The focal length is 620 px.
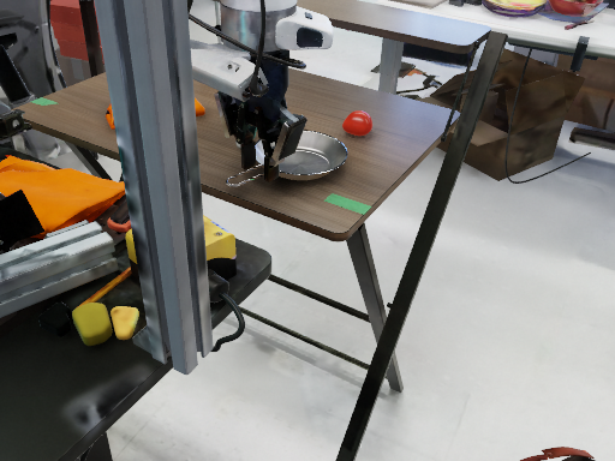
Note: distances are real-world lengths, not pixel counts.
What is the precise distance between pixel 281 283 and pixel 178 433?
0.431 metres

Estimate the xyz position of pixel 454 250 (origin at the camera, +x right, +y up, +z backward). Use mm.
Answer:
(462, -62, -1956)

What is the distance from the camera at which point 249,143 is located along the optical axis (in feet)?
2.745

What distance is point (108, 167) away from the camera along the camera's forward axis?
90.26 inches

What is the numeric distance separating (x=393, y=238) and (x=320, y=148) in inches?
42.98

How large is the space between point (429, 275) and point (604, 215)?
76.0 centimetres

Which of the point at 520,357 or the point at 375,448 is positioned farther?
the point at 520,357

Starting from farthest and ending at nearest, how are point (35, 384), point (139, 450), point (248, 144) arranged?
point (139, 450)
point (248, 144)
point (35, 384)

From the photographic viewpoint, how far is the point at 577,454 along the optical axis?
118.6 centimetres

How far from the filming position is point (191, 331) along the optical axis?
506 mm

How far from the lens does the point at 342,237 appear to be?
783mm

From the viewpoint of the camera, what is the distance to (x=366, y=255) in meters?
0.898

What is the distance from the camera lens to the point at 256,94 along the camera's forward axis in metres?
0.642

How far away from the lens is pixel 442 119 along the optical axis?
3.504 feet

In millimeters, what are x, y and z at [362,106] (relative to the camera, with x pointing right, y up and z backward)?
(96, 219, -1100)

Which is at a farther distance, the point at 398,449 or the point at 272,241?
the point at 272,241

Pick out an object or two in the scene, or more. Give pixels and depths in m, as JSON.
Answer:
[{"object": "yellow toy", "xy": [120, 323], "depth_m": 0.556}, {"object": "red round fruit", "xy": [364, 124], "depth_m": 0.977}]

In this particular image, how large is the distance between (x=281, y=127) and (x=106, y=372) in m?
0.367
